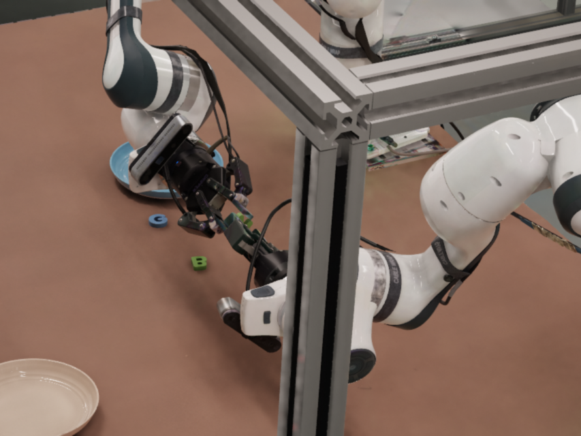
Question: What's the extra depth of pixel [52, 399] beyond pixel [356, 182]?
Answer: 1.56 metres

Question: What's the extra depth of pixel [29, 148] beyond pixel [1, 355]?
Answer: 0.53 metres

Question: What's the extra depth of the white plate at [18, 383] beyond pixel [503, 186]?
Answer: 0.56 metres

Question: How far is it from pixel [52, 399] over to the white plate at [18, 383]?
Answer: 0.07 metres

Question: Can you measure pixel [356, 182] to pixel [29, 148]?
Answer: 2.26 metres

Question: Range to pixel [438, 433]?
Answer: 3.05 metres

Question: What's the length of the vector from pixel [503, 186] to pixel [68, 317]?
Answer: 0.96 metres

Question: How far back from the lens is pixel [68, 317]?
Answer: 3.27 metres

